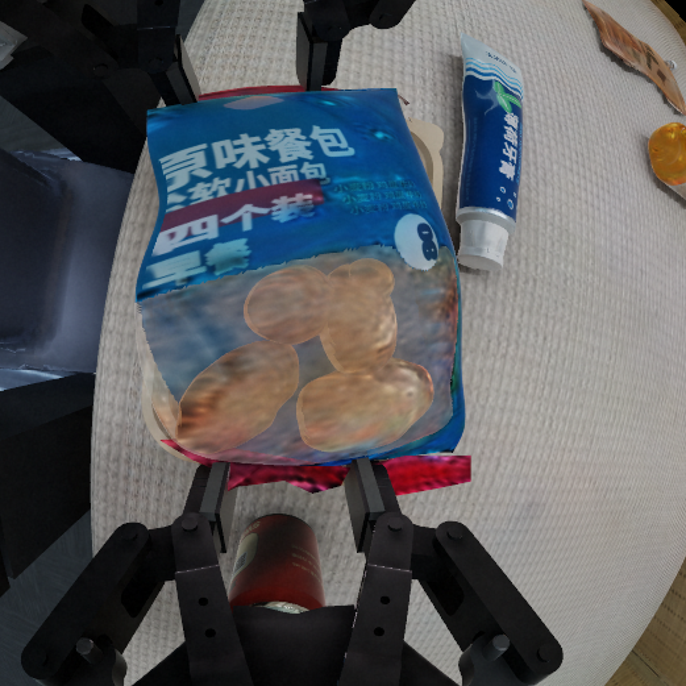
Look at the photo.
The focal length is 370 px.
camera to the blue snack bag at (295,256) distance pls
Use inches. A rough figure will do. I'd estimate 4 in.
So how far is the point at (435,662) from the blue snack bag at (295,256) in inches? A rough figure will do. Around 14 in, point to point.
Estimate the distance between the camera and the point at (124,329). Use inches. A rough figure will do. Maybe 8 in.
